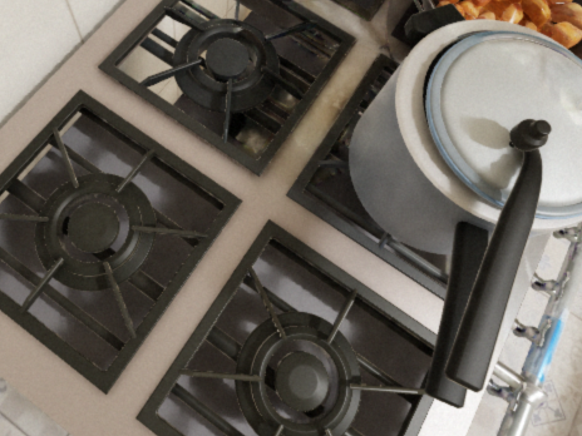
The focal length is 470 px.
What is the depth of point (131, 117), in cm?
71.9
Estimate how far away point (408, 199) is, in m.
0.55
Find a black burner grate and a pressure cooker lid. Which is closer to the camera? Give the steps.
Black burner grate: pixel (108, 69), depth ≈ 73.0 cm
Pressure cooker lid: pixel (536, 162), depth ≈ 44.9 cm
Compare the depths: 44.9 < 73.0
Answer: pressure cooker lid
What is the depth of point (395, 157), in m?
0.53
